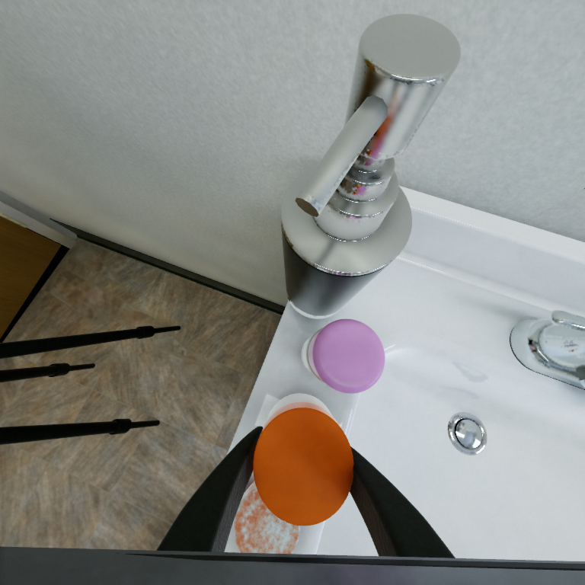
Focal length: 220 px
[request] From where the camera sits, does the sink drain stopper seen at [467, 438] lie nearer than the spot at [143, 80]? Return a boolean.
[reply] False
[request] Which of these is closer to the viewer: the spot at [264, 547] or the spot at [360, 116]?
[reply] The spot at [360, 116]
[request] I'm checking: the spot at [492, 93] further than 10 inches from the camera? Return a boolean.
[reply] False
